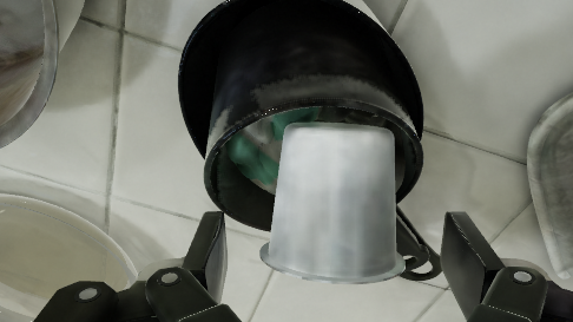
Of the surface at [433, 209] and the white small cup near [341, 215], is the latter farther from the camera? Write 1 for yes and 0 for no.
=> 0
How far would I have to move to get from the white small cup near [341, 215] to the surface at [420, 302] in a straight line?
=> 21.9 centimeters
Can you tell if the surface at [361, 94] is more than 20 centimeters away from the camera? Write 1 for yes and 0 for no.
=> 0
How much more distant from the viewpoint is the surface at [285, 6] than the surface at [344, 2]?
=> 2.5 centimeters
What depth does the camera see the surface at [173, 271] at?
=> 12.3 centimeters
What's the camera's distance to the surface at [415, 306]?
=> 33.5 centimeters
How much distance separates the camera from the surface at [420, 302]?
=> 33.2 centimeters
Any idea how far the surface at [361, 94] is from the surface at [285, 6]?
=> 5.2 centimeters
